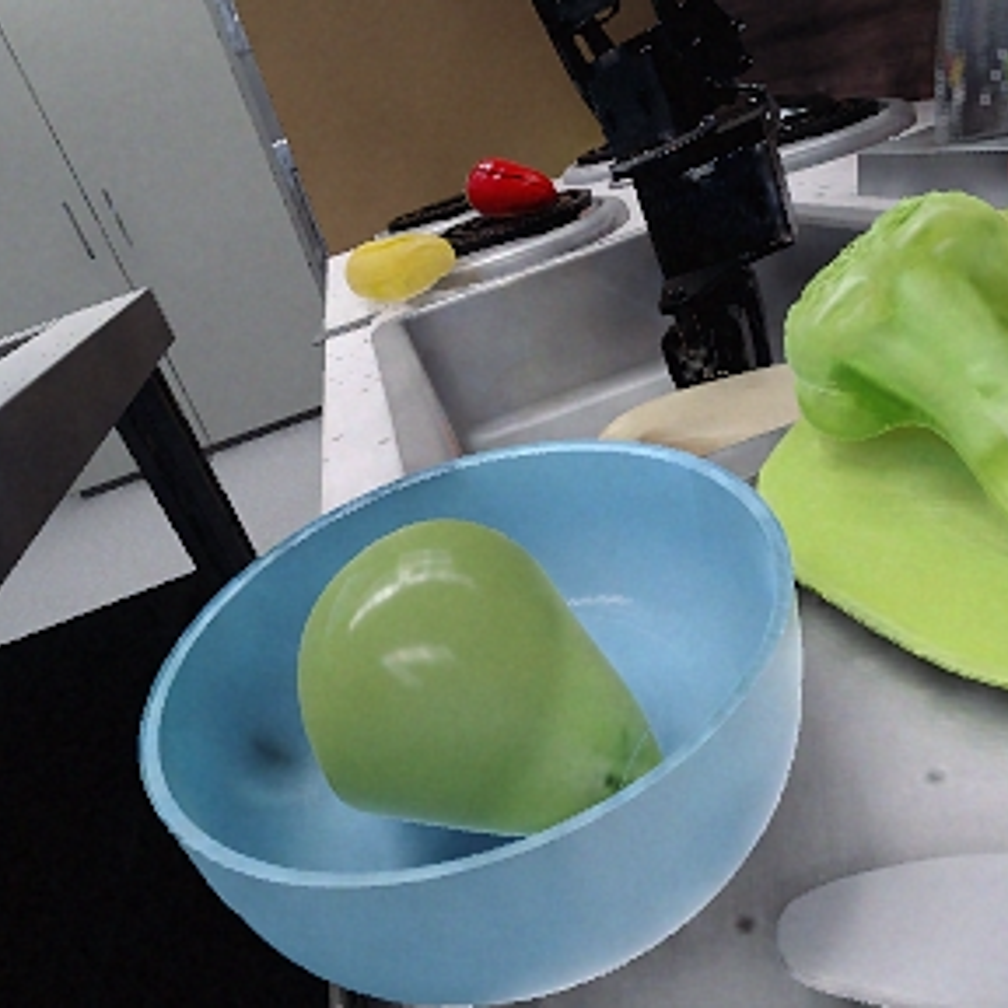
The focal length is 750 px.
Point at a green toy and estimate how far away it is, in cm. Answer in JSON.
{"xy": [435, 715], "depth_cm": 7.0}
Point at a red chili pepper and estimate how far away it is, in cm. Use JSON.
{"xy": [533, 190], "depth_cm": 38.7}
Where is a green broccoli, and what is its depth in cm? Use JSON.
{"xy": [887, 302], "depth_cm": 10.3}
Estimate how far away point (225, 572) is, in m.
0.642
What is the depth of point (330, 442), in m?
0.236
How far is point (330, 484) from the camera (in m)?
0.205
